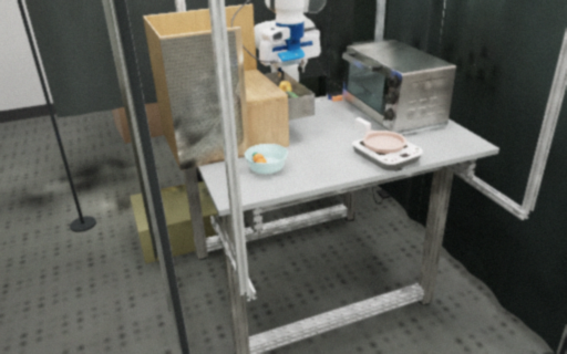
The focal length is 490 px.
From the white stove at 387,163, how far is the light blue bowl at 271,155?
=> 35 centimeters
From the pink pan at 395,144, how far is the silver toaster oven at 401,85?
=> 19 centimeters
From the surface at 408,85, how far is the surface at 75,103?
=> 168 centimeters
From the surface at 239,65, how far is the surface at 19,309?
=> 161 centimeters
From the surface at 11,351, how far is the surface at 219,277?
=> 90 centimeters
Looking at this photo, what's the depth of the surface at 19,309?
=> 221 centimeters
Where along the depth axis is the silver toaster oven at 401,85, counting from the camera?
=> 155 centimeters
